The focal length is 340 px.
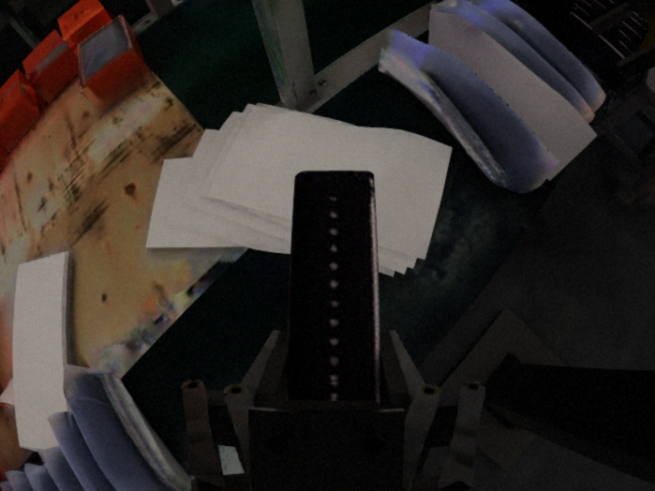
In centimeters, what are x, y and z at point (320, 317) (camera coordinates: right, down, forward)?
(-0.3, 3.6, 16.9)

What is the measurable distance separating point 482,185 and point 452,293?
135mm

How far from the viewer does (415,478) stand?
3.07 inches

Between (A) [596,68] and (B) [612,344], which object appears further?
(B) [612,344]

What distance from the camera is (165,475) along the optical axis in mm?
252

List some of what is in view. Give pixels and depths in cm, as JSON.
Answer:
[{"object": "red-orange box", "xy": [133, 64], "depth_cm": 42.2}, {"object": "black rectangular box", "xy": [321, 328], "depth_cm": 16.7}, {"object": "packed bag", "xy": [498, 143], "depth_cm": 29.6}]

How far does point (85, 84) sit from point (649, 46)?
0.77 m

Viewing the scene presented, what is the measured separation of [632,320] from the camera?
968mm

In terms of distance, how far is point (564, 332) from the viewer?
1.00 metres

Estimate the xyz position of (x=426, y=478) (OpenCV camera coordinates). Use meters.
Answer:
(0.028, 0.067, 0.077)

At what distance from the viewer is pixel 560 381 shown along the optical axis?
1.990ft

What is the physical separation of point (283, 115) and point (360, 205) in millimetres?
251

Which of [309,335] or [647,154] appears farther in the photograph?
[647,154]

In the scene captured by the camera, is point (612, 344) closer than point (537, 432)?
No

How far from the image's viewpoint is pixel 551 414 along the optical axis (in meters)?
0.55

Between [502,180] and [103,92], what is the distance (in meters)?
0.60

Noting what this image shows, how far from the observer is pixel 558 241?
1.09 metres

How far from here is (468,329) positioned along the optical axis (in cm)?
103.7
